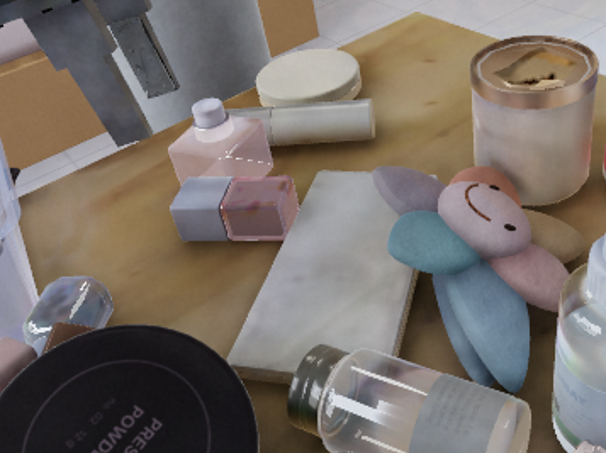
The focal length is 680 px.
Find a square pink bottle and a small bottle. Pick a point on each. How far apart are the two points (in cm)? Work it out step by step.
Square pink bottle: pixel (226, 143), depth ~ 37.8 cm
Small bottle: pixel (255, 202), depth ~ 34.7 cm
Offset in the image plane ~ 3.8 cm
Depth offset = 37.8 - 34.7 = 3.1 cm
Distance = sqrt(offset in the image plane**2 + depth offset**2) = sqrt(3.8**2 + 3.1**2) = 4.9 cm
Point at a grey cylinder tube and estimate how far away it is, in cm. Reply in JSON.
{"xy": [335, 123], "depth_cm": 41.2}
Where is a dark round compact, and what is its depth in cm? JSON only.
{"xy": [134, 418], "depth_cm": 23.3}
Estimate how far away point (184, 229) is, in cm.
36.1
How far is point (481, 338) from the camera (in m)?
0.249
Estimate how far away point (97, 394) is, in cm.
23.6
